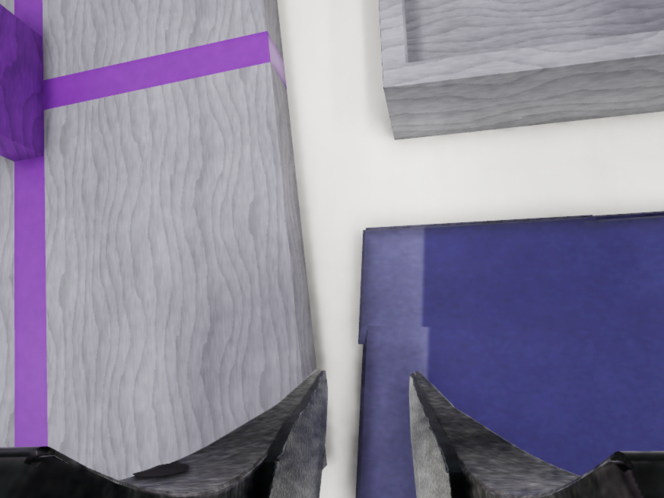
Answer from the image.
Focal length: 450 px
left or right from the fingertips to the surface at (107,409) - Left
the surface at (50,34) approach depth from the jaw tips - 5.4 inches
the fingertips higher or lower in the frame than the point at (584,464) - Higher
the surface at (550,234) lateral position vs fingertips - Right: 2.6 inches
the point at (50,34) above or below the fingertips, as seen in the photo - Above
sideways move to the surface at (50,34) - Left: 5.6 inches
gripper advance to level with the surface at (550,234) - 2.1 inches
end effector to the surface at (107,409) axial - 0.4 inches
